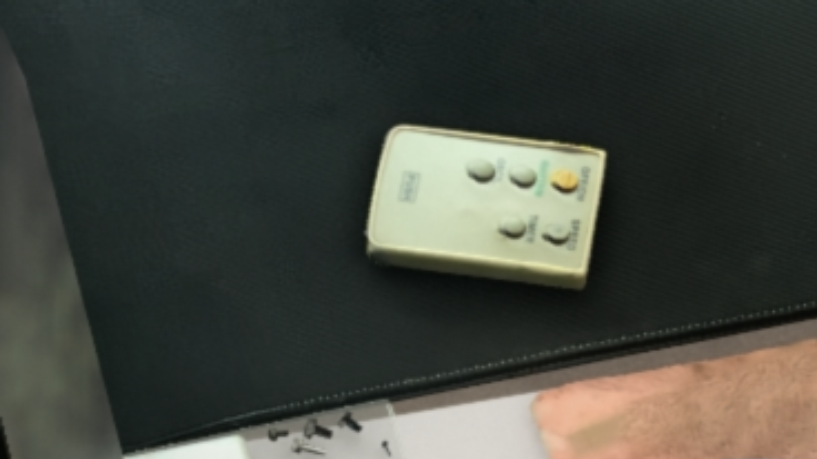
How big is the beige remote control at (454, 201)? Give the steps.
Physical span ≈ 7.8 cm
Edges: (373, 191), (594, 219)
Span in the image = √((594 − 373)² + (219 − 191)²) = 223 px
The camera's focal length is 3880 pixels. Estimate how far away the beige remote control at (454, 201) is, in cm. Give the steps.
Distance = focal length × physical span ÷ span in the image = 3880 × 7.8 ÷ 223 = 135.7 cm
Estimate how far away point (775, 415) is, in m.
1.328
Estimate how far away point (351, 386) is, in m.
1.326
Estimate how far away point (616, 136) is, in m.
1.386
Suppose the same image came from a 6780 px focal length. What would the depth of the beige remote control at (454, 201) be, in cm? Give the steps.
Distance = focal length × physical span ÷ span in the image = 6780 × 7.8 ÷ 223 = 237.1 cm
